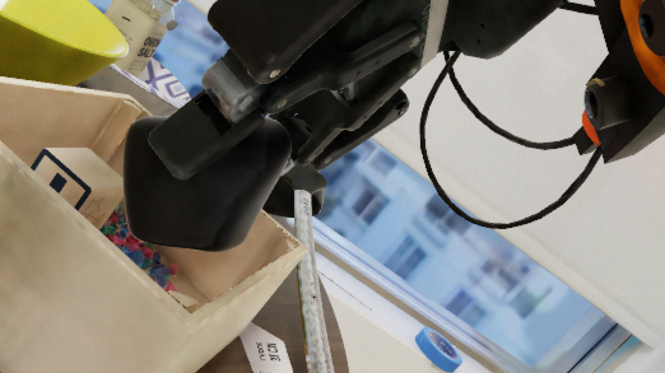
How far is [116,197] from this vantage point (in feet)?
0.875

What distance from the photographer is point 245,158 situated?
0.205 metres

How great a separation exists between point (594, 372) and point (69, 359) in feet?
4.298

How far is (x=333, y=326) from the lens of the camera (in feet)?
1.304

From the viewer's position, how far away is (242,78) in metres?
0.184

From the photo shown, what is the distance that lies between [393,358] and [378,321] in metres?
0.075

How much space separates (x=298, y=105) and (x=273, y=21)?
0.081 meters

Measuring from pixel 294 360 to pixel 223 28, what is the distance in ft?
0.687

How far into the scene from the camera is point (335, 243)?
122.7cm

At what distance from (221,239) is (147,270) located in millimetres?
96

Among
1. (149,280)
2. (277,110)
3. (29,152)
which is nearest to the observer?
(149,280)

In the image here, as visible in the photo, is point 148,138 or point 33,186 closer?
point 33,186

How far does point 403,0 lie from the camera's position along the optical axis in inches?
7.75

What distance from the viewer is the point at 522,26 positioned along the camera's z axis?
21.7 centimetres

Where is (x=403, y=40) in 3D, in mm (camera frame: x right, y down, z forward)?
(25, -52, 206)

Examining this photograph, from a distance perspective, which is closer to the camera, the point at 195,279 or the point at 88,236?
the point at 88,236

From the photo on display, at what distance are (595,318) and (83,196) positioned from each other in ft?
4.438

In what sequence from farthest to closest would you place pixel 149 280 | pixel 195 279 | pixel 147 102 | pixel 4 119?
pixel 147 102 → pixel 195 279 → pixel 4 119 → pixel 149 280

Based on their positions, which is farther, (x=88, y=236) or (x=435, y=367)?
(x=435, y=367)

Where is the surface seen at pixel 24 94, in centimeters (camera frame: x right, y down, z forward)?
(-12.8, -3.8, 23.5)

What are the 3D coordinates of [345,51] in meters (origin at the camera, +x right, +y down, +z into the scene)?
(0.005, -0.048, 0.205)

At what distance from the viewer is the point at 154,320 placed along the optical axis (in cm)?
17.0

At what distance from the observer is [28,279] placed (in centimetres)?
17.8
